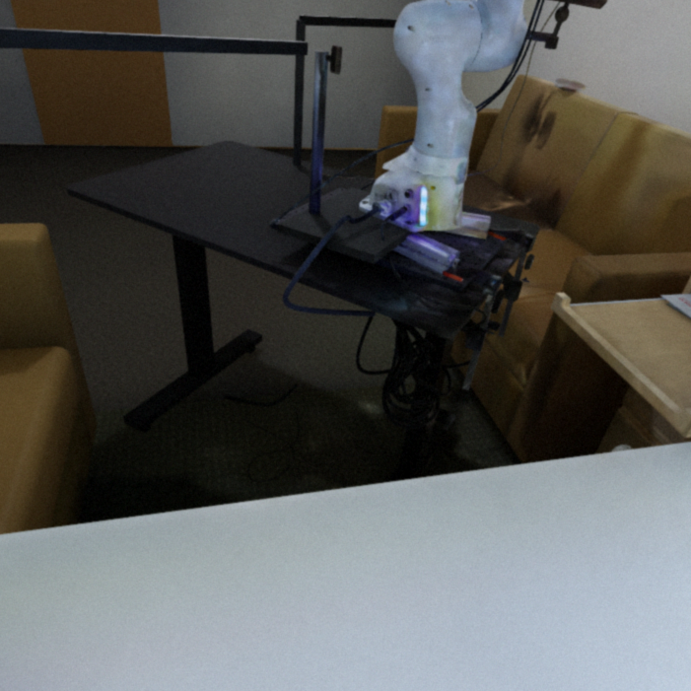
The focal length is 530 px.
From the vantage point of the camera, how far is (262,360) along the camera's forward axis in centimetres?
202.0

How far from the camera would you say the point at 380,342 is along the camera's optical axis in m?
2.189

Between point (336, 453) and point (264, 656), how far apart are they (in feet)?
4.068

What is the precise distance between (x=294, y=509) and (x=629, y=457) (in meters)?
0.405

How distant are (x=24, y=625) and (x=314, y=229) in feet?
2.620

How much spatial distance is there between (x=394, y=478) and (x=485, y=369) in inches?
20.54

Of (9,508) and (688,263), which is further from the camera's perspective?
(688,263)

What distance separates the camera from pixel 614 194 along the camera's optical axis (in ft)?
6.232

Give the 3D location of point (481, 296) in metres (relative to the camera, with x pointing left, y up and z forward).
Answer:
(-0.258, 0.093, 1.016)

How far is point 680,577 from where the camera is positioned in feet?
1.676

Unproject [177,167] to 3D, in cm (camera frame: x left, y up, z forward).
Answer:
(46.2, 49.1, 146.7)

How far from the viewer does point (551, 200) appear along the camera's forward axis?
2199mm

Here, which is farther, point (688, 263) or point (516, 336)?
point (516, 336)

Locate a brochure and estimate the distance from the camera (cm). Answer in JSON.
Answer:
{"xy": [684, 302], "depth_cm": 114.4}

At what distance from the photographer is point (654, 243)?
1.728 metres

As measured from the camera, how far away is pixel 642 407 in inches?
51.96

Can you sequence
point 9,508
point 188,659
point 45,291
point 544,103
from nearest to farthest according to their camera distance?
point 188,659
point 9,508
point 45,291
point 544,103

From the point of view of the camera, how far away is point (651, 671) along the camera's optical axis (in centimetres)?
43.5
